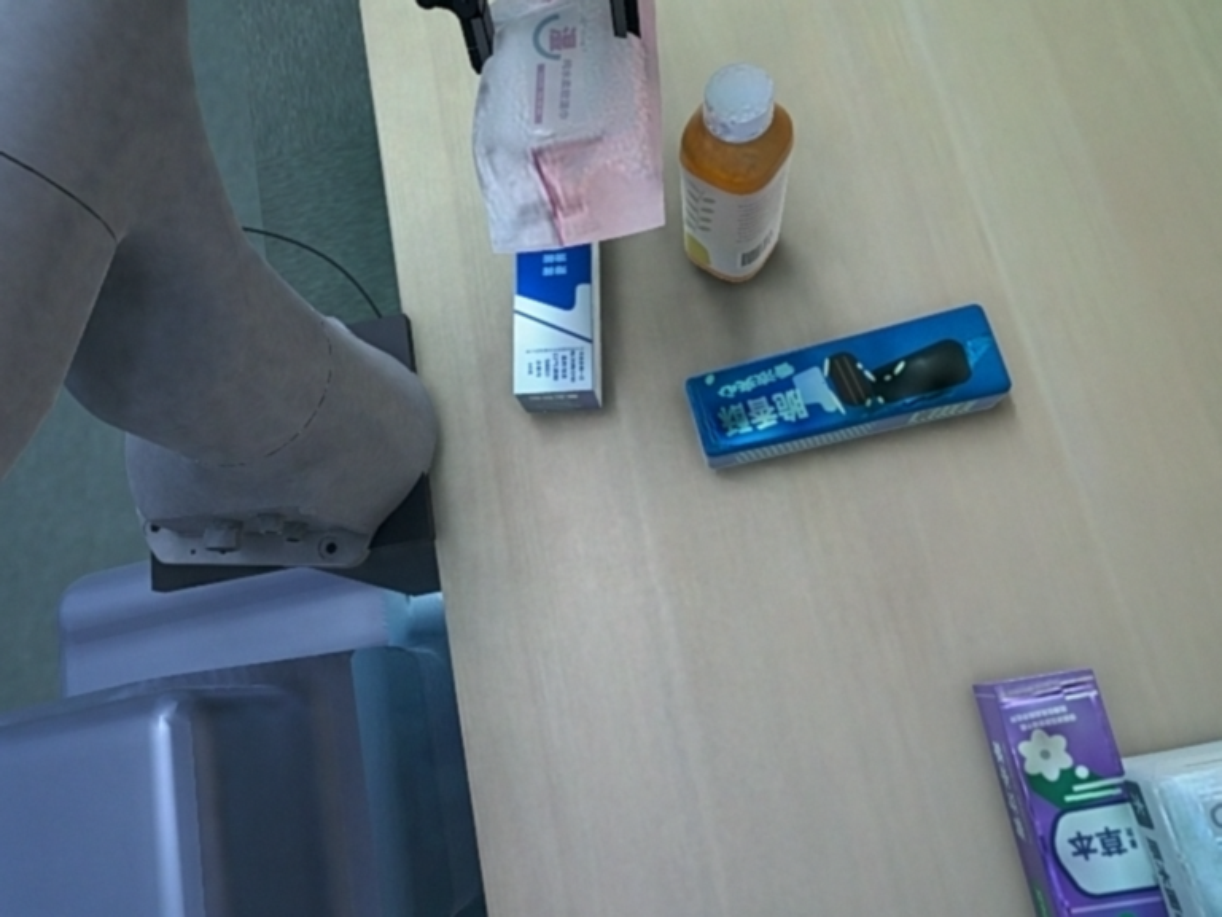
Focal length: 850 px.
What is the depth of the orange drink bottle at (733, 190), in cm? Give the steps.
Actual span ≈ 6.6 cm
Edge pixels: (682, 192), (785, 190)
Apparent span = √((785 − 682)² + (192 − 190)²) = 103 px
Distance = focal length × actual span ÷ apparent span = 850 × 6.6 ÷ 103 = 54.5 cm
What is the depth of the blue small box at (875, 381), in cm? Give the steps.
Actual span ≈ 19.9 cm
Edge pixels: (697, 428), (999, 350)
Apparent span = √((999 − 697)² + (428 − 350)²) = 312 px
Distance = focal length × actual span ÷ apparent span = 850 × 19.9 ÷ 312 = 54.2 cm
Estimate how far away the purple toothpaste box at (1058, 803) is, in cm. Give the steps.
Actual span ≈ 6.6 cm
Edge pixels: (1008, 817), (1123, 786)
Apparent span = √((1123 − 1008)² + (817 − 786)²) = 119 px
Distance = focal length × actual span ÷ apparent span = 850 × 6.6 ÷ 119 = 47.1 cm
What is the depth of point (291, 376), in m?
0.44
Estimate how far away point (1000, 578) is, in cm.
54.8
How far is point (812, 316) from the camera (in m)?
0.61
